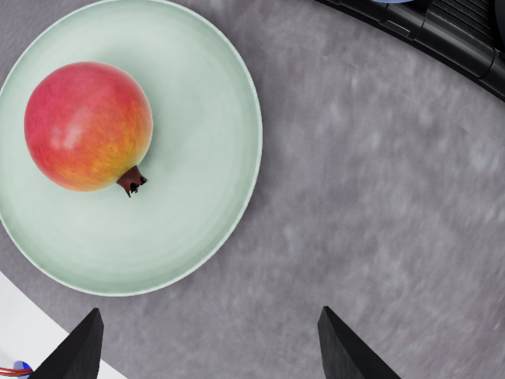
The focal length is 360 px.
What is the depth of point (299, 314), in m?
0.215
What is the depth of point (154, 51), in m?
0.244
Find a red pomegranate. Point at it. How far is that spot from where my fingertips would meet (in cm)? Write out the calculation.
Where the fingertips would meet: at (211, 324), depth ≈ 11.0 cm
Red pomegranate: at (81, 121), depth ≈ 16.8 cm
Ahead = object depth − fingertip depth = 16.8 − 11.0 = 5.8 cm
Right of the fingertips ≈ -6.3 cm
Down from the fingertips ≈ -7.4 cm
Straight-line distance = √(ahead² + right² + down²) = √(5.8² + (-6.3)² + (-7.4)²) = 11.3 cm
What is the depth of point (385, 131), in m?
0.217
